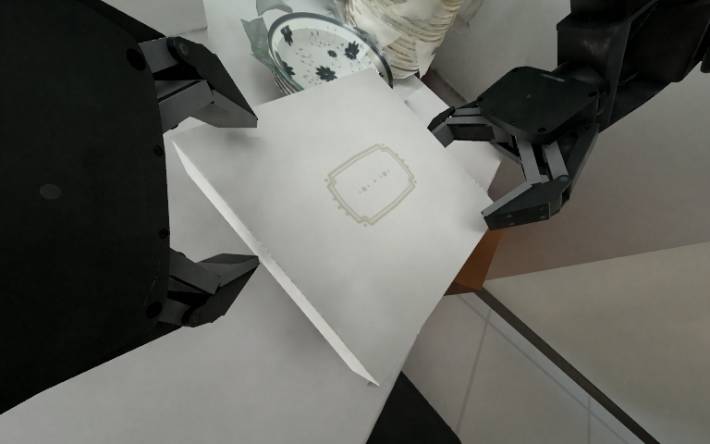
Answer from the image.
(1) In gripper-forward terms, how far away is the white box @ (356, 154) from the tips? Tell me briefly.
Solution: Something like 38 millimetres.
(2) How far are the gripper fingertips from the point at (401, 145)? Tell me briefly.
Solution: That's about 136 millimetres.
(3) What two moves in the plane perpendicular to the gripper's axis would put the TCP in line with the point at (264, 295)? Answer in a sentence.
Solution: It's 28 millimetres left and 105 millimetres down in the gripper's frame.
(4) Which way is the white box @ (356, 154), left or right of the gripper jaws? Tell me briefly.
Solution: Looks like right.
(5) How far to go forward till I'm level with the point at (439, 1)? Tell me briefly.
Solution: I'd say 247 millimetres.
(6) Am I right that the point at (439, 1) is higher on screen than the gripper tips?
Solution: Yes.
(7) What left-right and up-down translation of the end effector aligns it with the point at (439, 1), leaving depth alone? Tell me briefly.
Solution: Jog 178 millimetres right and 296 millimetres up.
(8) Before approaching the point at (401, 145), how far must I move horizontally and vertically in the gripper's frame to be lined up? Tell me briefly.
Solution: The gripper should go 110 millimetres right and 44 millimetres up.
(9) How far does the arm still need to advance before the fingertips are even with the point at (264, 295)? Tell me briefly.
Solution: About 65 millimetres.
